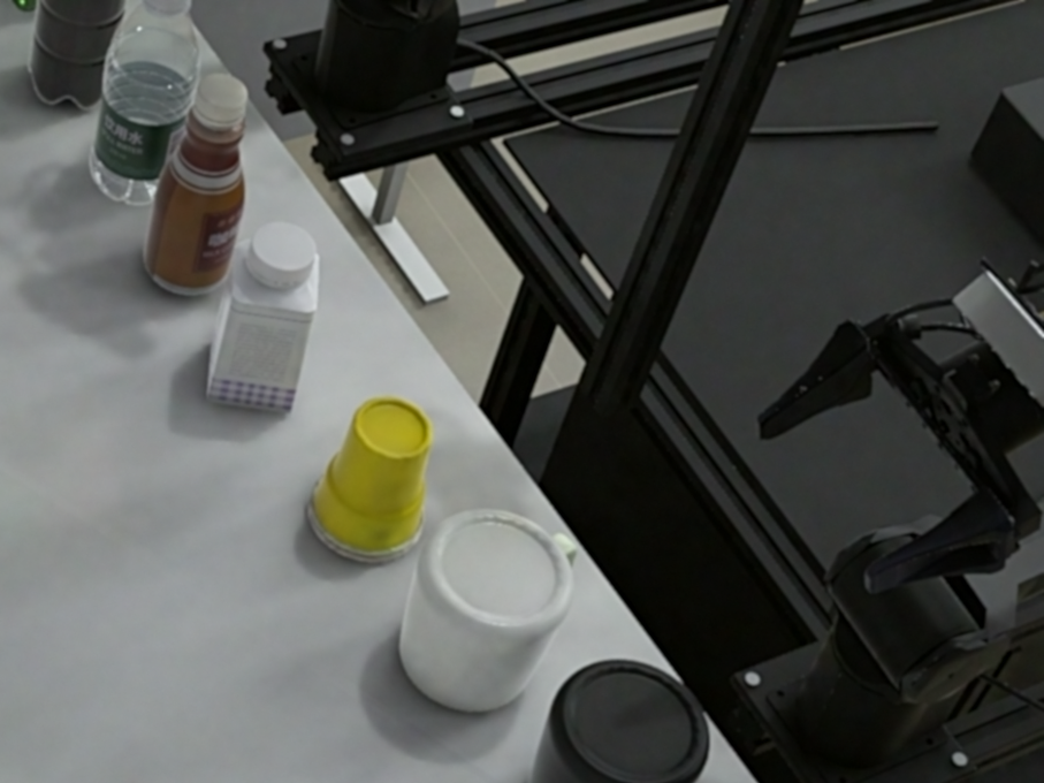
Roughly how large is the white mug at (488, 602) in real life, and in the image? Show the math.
True size ≈ 12.1 cm
Endpoints: (463, 710), (510, 512)
Size in the image = √((510 - 463)² + (710 - 512)²) = 204 px
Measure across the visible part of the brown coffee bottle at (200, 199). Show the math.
True size ≈ 5.7 cm
Endpoints: (155, 190), (243, 208)
Size in the image = √((243 - 155)² + (208 - 190)²) = 90 px
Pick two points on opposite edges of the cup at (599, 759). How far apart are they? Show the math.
True size ≈ 9.4 cm
Endpoints: (537, 749), (699, 777)
Size in the image = √((699 - 537)² + (777 - 749)²) = 164 px
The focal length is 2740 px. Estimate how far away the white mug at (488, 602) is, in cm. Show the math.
Distance from the camera = focal length · true size / size in the image = 2740 · 12.1 / 204 = 162.5 cm
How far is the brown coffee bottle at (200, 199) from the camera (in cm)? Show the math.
Distance from the camera = focal length · true size / size in the image = 2740 · 5.7 / 90 = 173.5 cm
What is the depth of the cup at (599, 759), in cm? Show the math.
Distance from the camera = focal length · true size / size in the image = 2740 · 9.4 / 164 = 157.0 cm
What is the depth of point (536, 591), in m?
1.593
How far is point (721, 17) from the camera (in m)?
3.294
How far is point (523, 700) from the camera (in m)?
1.653
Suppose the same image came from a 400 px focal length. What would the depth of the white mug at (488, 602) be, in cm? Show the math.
Distance from the camera = focal length · true size / size in the image = 400 · 12.1 / 204 = 23.7 cm
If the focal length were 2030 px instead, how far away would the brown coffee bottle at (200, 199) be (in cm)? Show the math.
Distance from the camera = focal length · true size / size in the image = 2030 · 5.7 / 90 = 128.6 cm
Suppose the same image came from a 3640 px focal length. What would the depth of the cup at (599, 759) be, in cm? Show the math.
Distance from the camera = focal length · true size / size in the image = 3640 · 9.4 / 164 = 208.6 cm
